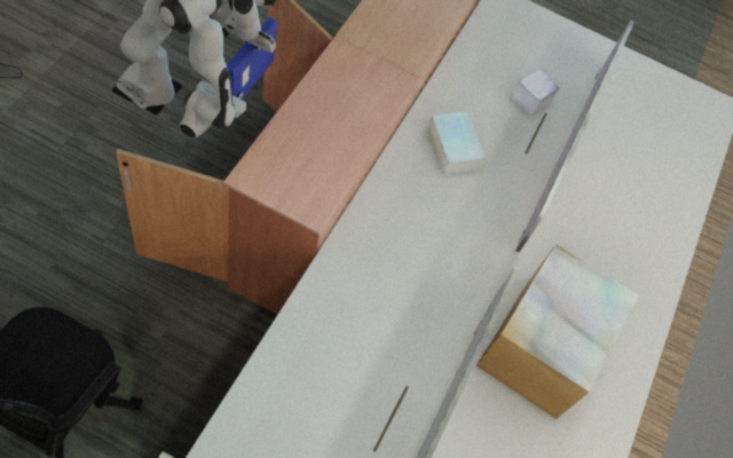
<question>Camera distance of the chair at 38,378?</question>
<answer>2.95m</answer>
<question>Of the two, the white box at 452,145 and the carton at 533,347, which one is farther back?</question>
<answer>The white box</answer>
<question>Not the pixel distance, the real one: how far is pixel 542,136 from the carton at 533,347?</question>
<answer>1.20m</answer>
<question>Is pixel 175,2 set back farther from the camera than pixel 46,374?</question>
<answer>No</answer>
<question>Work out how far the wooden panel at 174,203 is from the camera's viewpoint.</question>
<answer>3.19m</answer>
